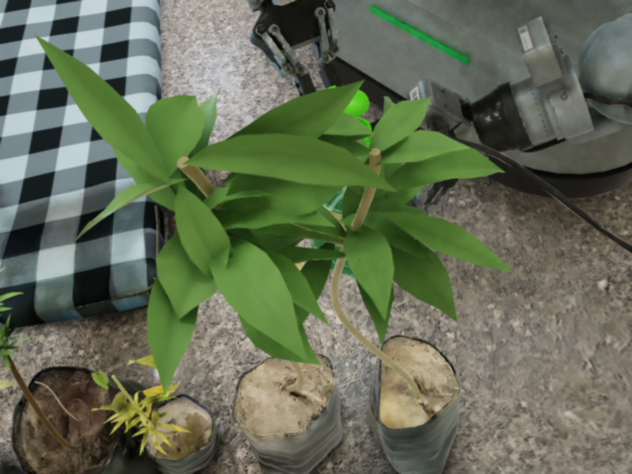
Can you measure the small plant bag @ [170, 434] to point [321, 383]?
About 175mm apart.
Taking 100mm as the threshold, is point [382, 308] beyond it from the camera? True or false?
True
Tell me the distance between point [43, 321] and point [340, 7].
Close to 595mm.
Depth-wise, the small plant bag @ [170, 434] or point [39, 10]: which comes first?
That would be the small plant bag @ [170, 434].
